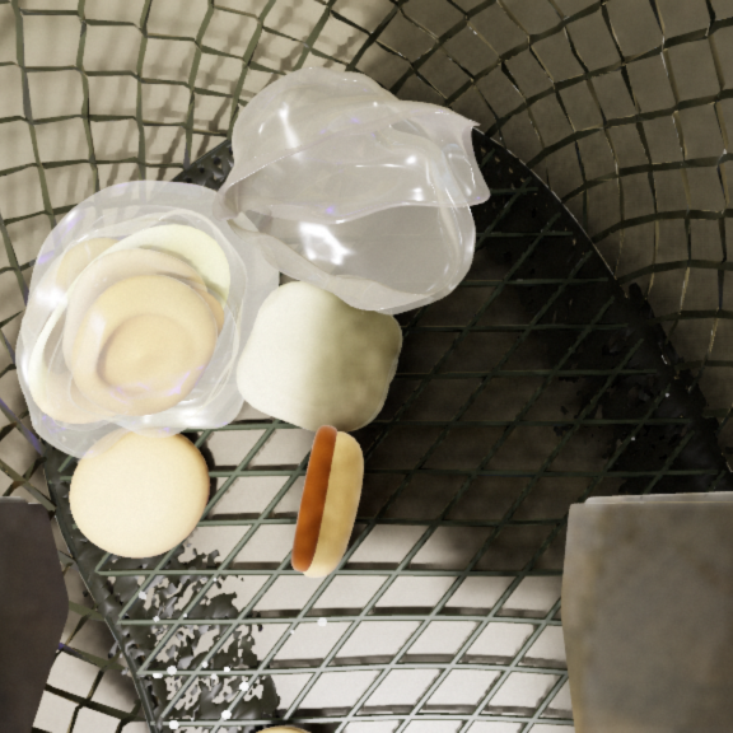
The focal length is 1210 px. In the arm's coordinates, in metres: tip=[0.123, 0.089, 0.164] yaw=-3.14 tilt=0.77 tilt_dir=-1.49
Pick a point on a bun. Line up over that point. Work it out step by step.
Bun: at (116, 504)
Where the gripper would land: (425, 548)
Error right in the image ~ -0.054 m
Error up in the image ~ 0.007 m
Image right, in the arm's axes = (cos(yaw), sin(yaw)) = (cos(-3.14), sin(-3.14)) = (-1.000, -0.002)
Image up, in the arm's axes = (-sin(yaw), cos(yaw)) = (0.002, -1.000)
Move = error right * image right + error up * image up = -0.054 * (-1.000, -0.002) + 0.007 * (0.002, -1.000) = (0.054, -0.007) m
New position = tip + move = (0.123, 0.089) + (0.054, -0.007) = (0.177, 0.082) m
Length of the move = sqrt(0.054**2 + (-0.007)**2) = 0.054 m
Lined up already (within 0.02 m)? 0.054 >= 0.02, so no
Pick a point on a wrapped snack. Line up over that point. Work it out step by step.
Wrapped snack: at (182, 294)
Where the gripper would land: (425, 548)
Error right in the image ~ -0.038 m
Error up in the image ~ 0.040 m
Image right, in the arm's axes = (cos(yaw), sin(yaw)) = (cos(-3.14), sin(-3.14)) = (-1.000, -0.002)
Image up, in the arm's axes = (-sin(yaw), cos(yaw)) = (0.002, -1.000)
Move = error right * image right + error up * image up = -0.038 * (-1.000, -0.002) + 0.040 * (0.002, -1.000) = (0.038, -0.040) m
New position = tip + move = (0.123, 0.089) + (0.038, -0.040) = (0.161, 0.049) m
Length of the move = sqrt(0.038**2 + (-0.040)**2) = 0.055 m
Lined up already (within 0.02 m)? 0.055 >= 0.02, so no
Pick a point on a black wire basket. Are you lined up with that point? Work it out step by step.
Black wire basket: at (573, 280)
Where the gripper would land: (425, 548)
Error right in the image ~ 0.026 m
Error up in the image ~ 0.047 m
Image right, in the arm's axes = (cos(yaw), sin(yaw)) = (cos(-3.14), sin(-3.14)) = (-1.000, -0.002)
Image up, in the arm's axes = (-sin(yaw), cos(yaw)) = (0.002, -1.000)
Move = error right * image right + error up * image up = 0.026 * (-1.000, -0.002) + 0.047 * (0.002, -1.000) = (-0.026, -0.047) m
New position = tip + move = (0.123, 0.089) + (-0.026, -0.047) = (0.097, 0.042) m
Length of the move = sqrt((-0.026)**2 + (-0.047)**2) = 0.054 m
Lined up (within 0.02 m)? 0.054 >= 0.02, so no
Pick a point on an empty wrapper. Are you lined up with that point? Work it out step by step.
Empty wrapper: at (396, 195)
Where the gripper would land: (425, 548)
Error right in the image ~ -0.004 m
Error up in the image ~ 0.059 m
Image right, in the arm's axes = (cos(yaw), sin(yaw)) = (cos(-3.14), sin(-3.14)) = (-1.000, -0.002)
Image up, in the arm's axes = (-sin(yaw), cos(yaw)) = (0.002, -1.000)
Move = error right * image right + error up * image up = -0.004 * (-1.000, -0.002) + 0.059 * (0.002, -1.000) = (0.004, -0.059) m
New position = tip + move = (0.123, 0.089) + (0.004, -0.059) = (0.127, 0.030) m
Length of the move = sqrt(0.004**2 + (-0.059)**2) = 0.059 m
Lined up (within 0.02 m)? 0.059 >= 0.02, so no
